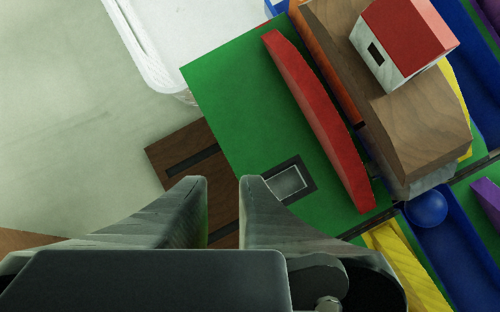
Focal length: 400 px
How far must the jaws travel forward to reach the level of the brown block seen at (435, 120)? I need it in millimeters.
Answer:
50 millimeters
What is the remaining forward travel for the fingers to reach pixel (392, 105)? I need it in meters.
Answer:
0.053 meters
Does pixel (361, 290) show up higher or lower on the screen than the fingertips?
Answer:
Lower
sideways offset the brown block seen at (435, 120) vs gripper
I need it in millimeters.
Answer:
Right 88 millimeters
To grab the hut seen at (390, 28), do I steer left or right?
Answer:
Right
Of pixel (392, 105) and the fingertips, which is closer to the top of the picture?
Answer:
Pixel (392, 105)
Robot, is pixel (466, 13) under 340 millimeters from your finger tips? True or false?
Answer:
True
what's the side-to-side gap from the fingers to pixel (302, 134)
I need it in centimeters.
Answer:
Right 3.7 centimeters
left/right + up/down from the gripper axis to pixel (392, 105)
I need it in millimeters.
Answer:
Right 69 millimeters, then up 18 millimeters
